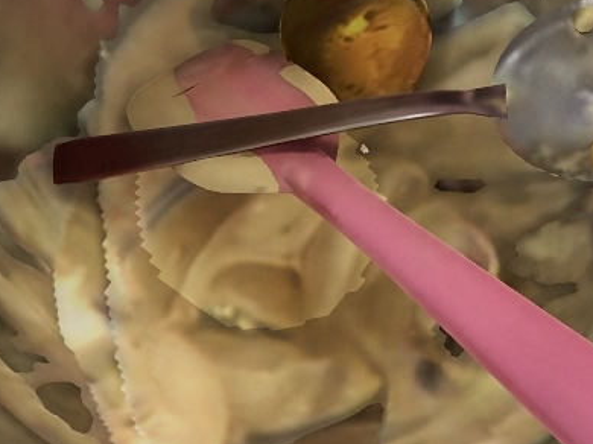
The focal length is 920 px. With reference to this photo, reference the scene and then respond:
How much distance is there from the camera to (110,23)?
30.7 cm

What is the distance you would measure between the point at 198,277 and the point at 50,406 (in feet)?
0.243

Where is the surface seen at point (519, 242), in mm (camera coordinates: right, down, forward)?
(74, 7, 306)

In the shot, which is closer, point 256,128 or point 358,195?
point 358,195

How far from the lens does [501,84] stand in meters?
0.236

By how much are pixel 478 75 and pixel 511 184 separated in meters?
0.038

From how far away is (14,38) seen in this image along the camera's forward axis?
0.280m

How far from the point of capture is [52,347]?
0.271 meters

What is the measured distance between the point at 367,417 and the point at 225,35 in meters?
0.139

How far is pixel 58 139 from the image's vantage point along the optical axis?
303 mm

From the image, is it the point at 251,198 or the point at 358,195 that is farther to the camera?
the point at 251,198

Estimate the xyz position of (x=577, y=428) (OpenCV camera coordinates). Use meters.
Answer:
(0.053, 0.039, 0.170)

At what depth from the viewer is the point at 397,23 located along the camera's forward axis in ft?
0.980

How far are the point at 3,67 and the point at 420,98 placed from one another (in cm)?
12.7

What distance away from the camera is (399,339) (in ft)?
1.012

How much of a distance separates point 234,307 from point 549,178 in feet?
0.362

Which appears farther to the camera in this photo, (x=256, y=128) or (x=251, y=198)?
(x=251, y=198)

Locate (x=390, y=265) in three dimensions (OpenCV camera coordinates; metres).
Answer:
(0.022, 0.010, 0.217)

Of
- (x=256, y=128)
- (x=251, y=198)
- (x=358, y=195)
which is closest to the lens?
(x=358, y=195)

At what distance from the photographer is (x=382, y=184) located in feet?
1.072

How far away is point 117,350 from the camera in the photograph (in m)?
0.286

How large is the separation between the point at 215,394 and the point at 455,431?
0.077m

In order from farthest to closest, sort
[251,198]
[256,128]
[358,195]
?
[251,198]
[256,128]
[358,195]
